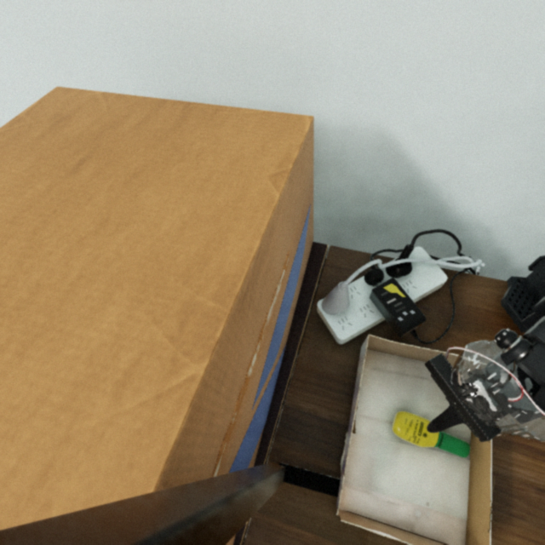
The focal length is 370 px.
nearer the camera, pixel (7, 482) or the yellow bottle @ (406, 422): pixel (7, 482)
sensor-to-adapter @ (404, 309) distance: 54.9 cm
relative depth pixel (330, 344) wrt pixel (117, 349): 34.6 cm
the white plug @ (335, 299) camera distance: 56.9 cm
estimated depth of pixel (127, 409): 22.5 cm
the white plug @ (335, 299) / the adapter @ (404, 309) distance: 10.1 cm
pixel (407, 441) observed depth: 51.9 cm
